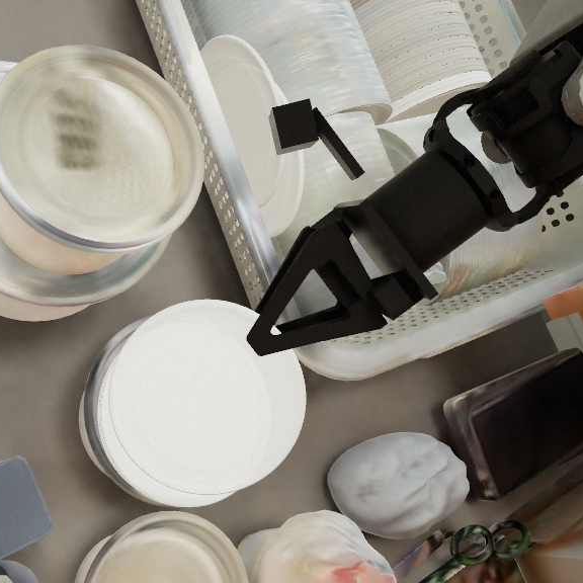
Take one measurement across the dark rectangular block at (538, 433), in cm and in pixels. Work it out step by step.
Real span ≈ 9.4 cm
Endpoints: (512, 371), (553, 468)
Apparent span = √((553 − 512)² + (468 − 371)²) = 105 px
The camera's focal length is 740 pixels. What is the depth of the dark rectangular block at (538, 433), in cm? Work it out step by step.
Distance from the camera = focal length × real span / apparent span = 740 × 9.4 / 105 = 66.2 cm
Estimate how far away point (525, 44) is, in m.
0.48
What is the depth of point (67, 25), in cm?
62.9
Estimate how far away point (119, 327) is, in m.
0.58
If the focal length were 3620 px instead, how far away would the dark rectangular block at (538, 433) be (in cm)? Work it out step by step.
Distance from the camera = focal length × real span / apparent span = 3620 × 9.4 / 105 = 324.1 cm
